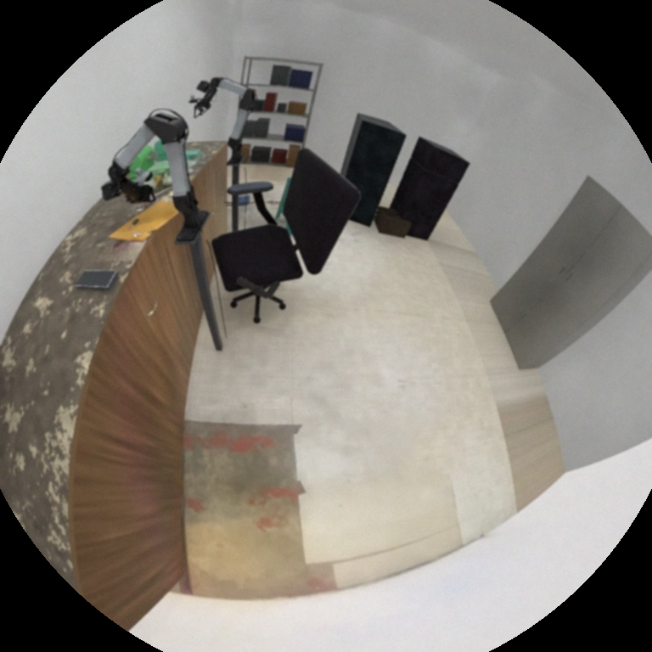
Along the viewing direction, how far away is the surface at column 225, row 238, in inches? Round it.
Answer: Around 54 in.
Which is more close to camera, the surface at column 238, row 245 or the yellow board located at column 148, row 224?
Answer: That's the yellow board located at column 148, row 224.
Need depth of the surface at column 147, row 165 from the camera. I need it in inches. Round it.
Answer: I'd say 34 in.
